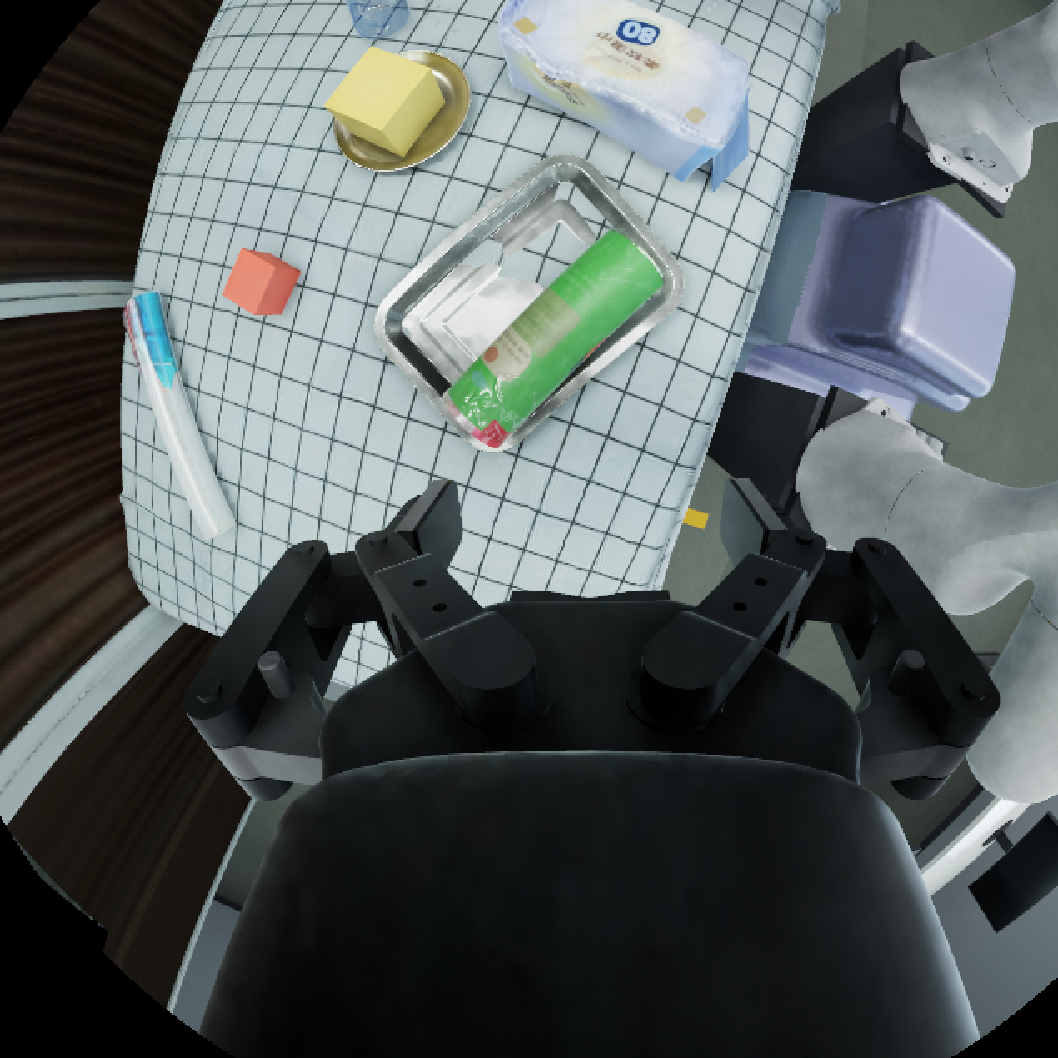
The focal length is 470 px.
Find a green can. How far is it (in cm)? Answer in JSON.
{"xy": [597, 279], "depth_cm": 34.4}
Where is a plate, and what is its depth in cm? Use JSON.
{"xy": [347, 142], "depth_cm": 33.1}
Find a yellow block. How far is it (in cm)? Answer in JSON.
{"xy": [394, 87], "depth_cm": 27.1}
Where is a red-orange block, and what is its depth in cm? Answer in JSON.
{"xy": [262, 292], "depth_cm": 33.0}
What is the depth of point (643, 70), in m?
0.26
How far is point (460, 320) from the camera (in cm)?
40.6
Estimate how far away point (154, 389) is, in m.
0.34
